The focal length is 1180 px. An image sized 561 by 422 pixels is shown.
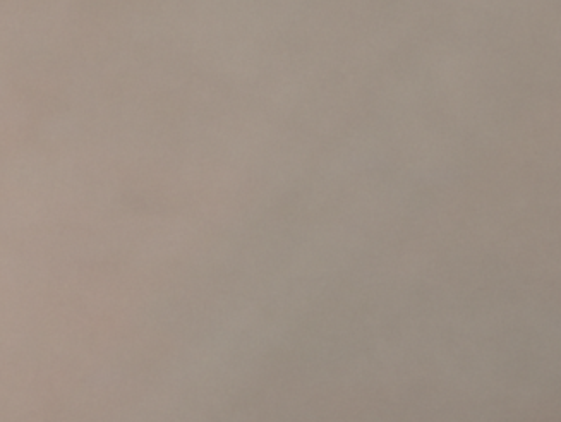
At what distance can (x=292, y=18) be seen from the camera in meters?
0.42

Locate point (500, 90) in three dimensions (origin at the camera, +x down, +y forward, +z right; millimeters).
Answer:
(-49, 475, 89)

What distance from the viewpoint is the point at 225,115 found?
1.506 feet

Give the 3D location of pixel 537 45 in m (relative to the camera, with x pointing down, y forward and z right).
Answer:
(-0.065, 0.457, 0.101)

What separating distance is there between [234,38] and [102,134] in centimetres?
6.8

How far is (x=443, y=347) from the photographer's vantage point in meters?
0.65

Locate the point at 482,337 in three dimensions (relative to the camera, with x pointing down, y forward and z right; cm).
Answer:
(7.0, 64.5, 11.1)

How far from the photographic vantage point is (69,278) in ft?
1.74

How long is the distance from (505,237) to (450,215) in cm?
4.0

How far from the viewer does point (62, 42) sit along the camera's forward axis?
41.3 centimetres

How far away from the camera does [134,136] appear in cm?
45.9

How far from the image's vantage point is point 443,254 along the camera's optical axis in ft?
1.87

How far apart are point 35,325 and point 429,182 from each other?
0.19 metres

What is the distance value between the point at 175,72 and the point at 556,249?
0.792ft

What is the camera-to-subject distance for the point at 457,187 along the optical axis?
1.724 feet

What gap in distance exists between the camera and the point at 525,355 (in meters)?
0.67
